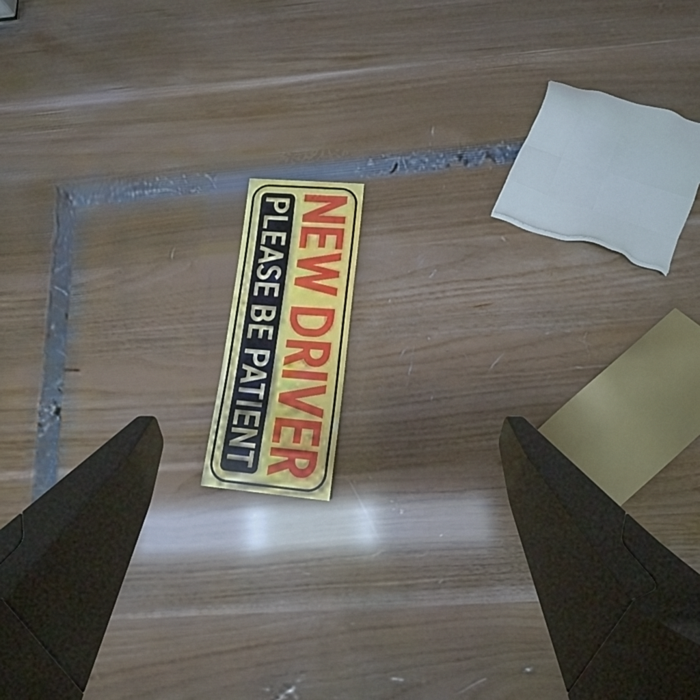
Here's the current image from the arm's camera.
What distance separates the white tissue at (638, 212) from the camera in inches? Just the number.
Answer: 15.9
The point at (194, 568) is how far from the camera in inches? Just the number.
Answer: 14.6
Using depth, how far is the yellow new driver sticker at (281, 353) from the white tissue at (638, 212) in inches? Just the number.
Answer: 12.5
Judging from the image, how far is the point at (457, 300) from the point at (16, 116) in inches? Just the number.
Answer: 17.7
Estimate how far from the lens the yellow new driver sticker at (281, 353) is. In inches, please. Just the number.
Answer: 15.7
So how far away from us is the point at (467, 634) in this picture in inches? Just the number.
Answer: 13.8
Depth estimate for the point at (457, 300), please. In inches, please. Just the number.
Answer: 15.8
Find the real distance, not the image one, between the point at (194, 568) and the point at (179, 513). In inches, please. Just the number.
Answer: 1.7
